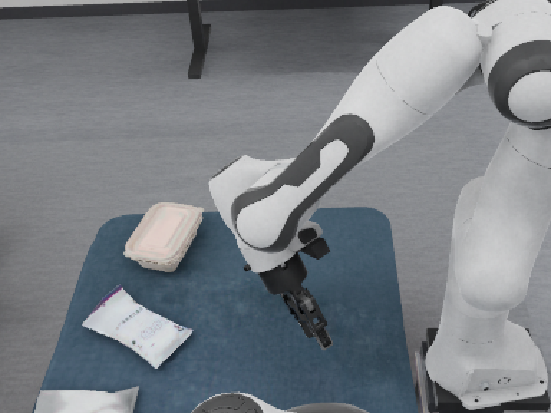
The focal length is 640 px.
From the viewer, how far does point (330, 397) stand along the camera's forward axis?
47.49 inches

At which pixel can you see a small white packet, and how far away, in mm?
(152,334), 1307 mm

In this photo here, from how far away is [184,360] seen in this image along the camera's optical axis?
129.4 centimetres

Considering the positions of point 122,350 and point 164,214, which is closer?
point 122,350

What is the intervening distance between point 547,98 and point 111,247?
1125 millimetres

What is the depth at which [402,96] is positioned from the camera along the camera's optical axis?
794 mm

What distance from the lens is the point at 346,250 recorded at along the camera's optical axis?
1.50m

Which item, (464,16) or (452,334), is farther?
(452,334)

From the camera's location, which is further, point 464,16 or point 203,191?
point 203,191

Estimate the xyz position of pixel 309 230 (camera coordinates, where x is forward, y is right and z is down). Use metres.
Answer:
(1.046, 0.055, 0.039)

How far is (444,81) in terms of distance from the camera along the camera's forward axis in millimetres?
775

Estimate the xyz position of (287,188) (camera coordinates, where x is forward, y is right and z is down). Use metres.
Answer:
(0.862, 0.016, -0.024)

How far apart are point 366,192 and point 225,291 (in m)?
1.50

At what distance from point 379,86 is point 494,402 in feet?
2.18

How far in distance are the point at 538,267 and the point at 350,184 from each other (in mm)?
874

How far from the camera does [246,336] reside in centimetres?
133.0

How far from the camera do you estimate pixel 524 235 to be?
89.5cm

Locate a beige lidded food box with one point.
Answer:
(168,241)

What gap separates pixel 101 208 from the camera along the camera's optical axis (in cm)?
284.4
